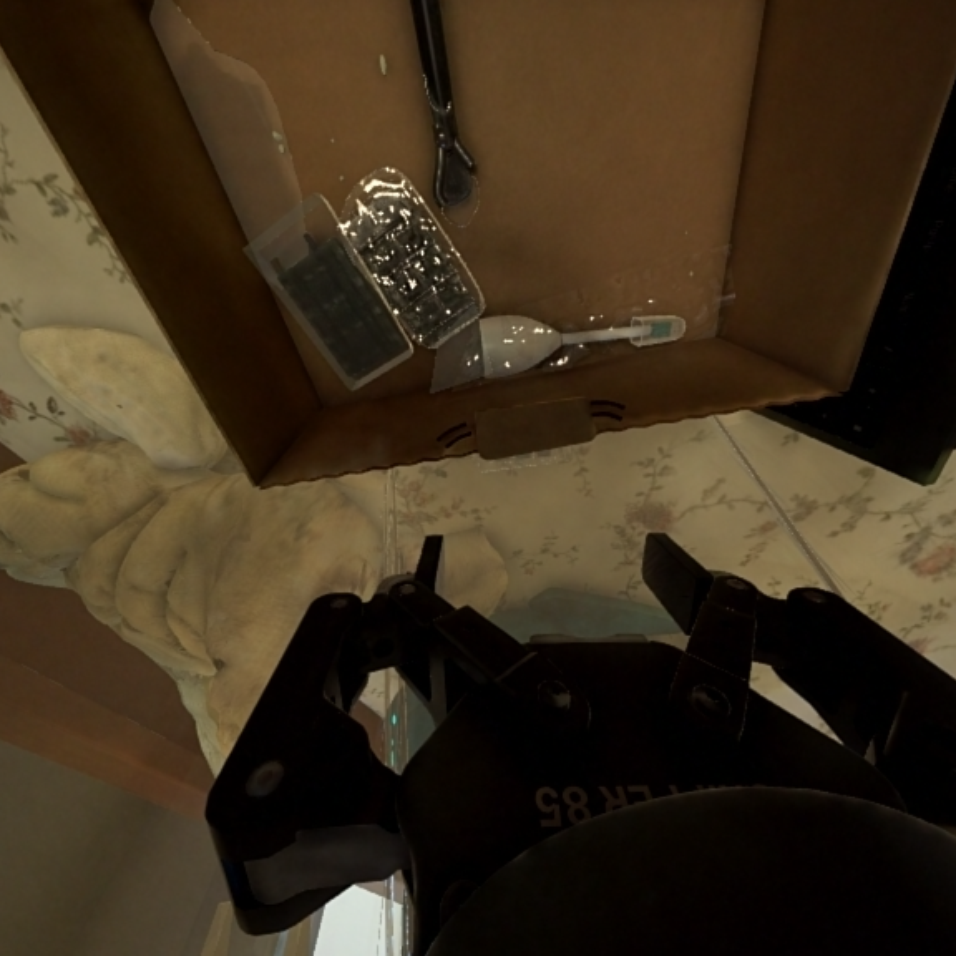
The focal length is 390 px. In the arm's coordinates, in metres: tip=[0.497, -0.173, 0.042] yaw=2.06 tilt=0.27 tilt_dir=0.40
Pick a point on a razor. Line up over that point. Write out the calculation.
Razor: pixel (427, 20)
Going straight down, the gripper lands at: (519, 428)
Offset right in the image ≈ -0.051 m
Offset up in the image ≈ 0.193 m
Image right, in the arm's axes = (cos(yaw), sin(yaw)) = (cos(2.06), sin(2.06)) = (-0.470, 0.883)
Image up, in the arm's axes = (-sin(yaw), cos(yaw)) = (-0.883, -0.470)
Move = offset right * image right + offset up * image up = -0.051 * (-0.470, 0.883) + 0.193 * (-0.883, -0.470) = (-0.146, -0.136) m
New position = tip + move = (0.497, -0.173) + (-0.146, -0.136) = (0.351, -0.309) m
Length of the move = sqrt((-0.146)^2 + (-0.136)^2) = 0.200 m
Lined up before moving (within 0.02 m)? 0.200 >= 0.02, so no
